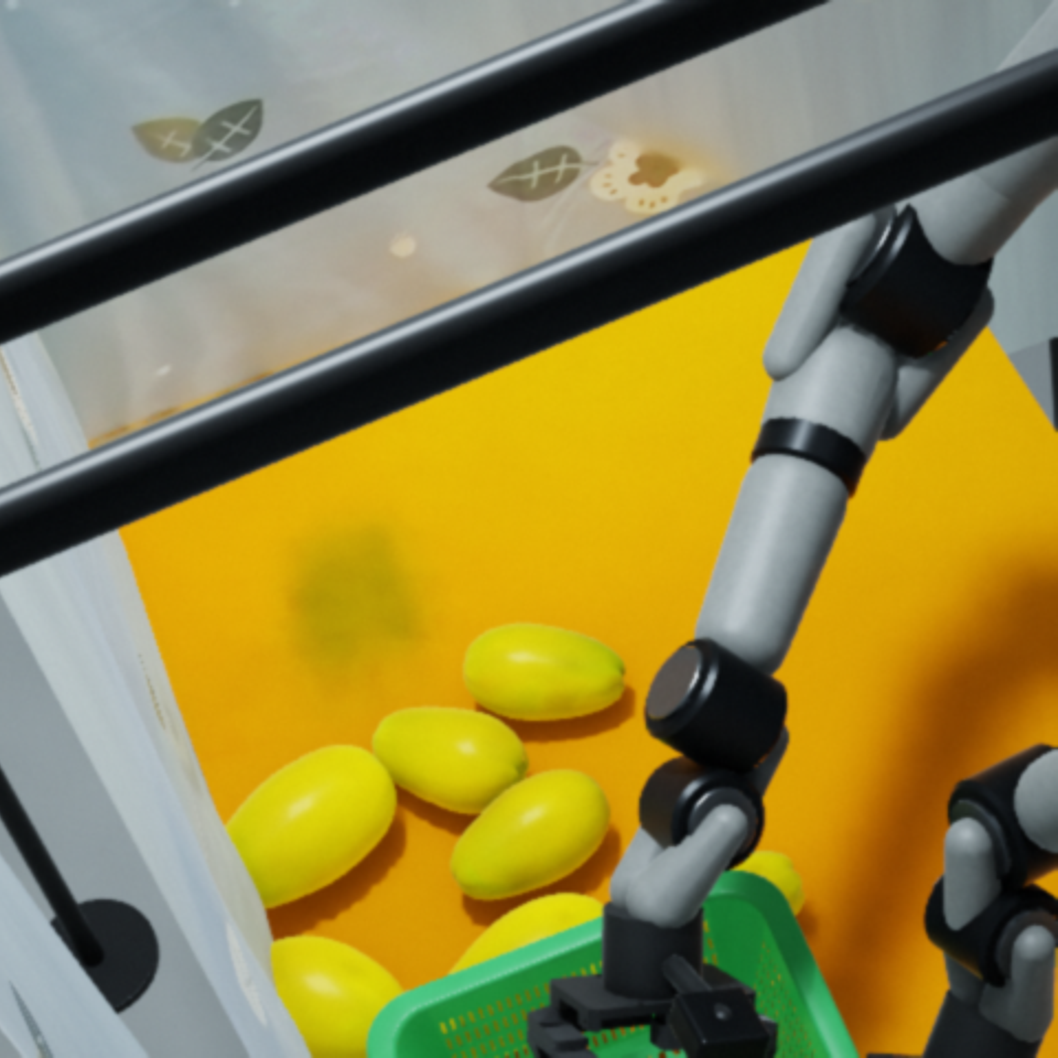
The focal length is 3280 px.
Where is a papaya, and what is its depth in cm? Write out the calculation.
Pixel: (510, 679)
Edges: (462, 672), (625, 672)
Apparent size = 625 - 462 = 163 px
Physical size: about 10.6 cm
Distance = focal length * physical size / apparent size = 3280 * 10.6 / 163 = 213.3 cm
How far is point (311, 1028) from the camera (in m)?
2.00
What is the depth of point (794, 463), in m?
1.86
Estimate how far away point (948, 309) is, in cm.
186.9
